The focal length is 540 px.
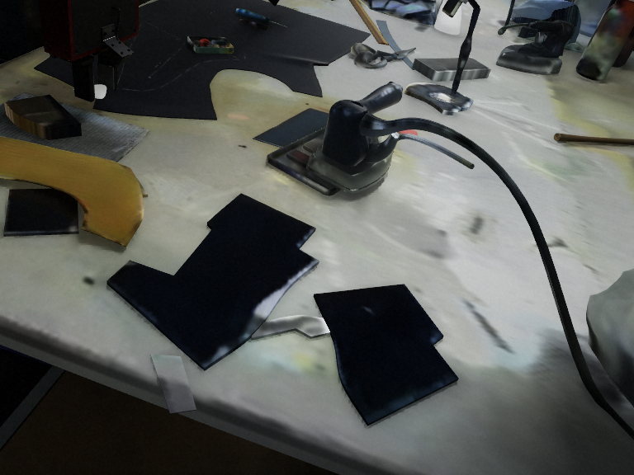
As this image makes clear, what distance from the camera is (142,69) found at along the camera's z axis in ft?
3.304

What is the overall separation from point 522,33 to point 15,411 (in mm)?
1527

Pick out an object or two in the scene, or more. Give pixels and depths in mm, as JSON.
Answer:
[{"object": "dark navy cloth", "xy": [214, 299], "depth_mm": 589}, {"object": "small dark iron", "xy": [509, 58], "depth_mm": 1479}]

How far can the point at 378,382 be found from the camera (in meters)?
0.549

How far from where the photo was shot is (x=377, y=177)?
0.834 m

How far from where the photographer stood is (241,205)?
2.397 ft

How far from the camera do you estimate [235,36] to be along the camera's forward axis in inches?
48.93

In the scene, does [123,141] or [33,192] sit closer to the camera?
[33,192]

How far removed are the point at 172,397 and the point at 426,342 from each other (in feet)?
0.914

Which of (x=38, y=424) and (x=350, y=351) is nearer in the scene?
(x=350, y=351)

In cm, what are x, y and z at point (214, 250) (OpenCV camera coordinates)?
(-12.3, 1.5, 65.1)

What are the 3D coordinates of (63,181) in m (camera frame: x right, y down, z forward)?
(-0.317, -0.071, 0.680)

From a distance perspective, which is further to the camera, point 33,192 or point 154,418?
point 154,418

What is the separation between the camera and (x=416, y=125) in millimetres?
698

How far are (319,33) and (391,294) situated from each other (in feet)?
3.091

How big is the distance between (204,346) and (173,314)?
5.0cm

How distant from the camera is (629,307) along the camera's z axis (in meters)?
0.607

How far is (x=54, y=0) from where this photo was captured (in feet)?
2.201
